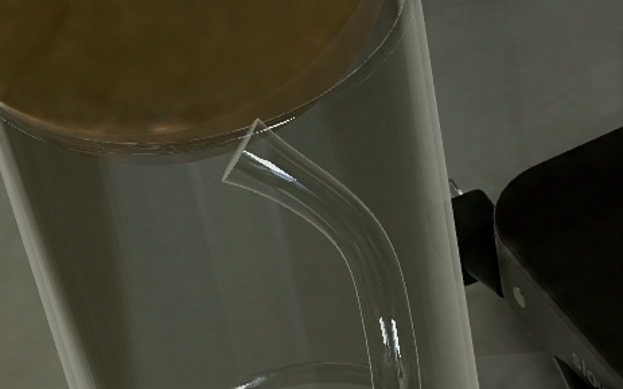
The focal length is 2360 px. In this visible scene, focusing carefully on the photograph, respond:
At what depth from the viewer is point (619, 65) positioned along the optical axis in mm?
842

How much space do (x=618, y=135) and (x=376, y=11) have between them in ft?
0.682

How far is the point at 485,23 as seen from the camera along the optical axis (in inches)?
34.34

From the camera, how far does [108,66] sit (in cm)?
54.2

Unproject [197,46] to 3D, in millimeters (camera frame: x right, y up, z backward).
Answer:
(-26, 34, -540)

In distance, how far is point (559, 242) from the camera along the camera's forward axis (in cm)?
71.9

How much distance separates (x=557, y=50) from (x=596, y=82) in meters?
0.024

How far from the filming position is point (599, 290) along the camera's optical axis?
0.701 meters

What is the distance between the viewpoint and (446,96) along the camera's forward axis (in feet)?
2.769

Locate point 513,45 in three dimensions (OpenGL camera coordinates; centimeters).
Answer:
(7.4, 5.5, -86.0)

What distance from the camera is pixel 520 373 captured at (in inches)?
28.99

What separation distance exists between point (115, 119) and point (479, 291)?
0.255m

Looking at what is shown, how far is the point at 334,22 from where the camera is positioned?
53.8 centimetres

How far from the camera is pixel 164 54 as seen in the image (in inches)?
21.29

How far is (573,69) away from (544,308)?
0.512 ft

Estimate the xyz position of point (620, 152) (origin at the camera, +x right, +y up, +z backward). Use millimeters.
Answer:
(98, 13, -745)
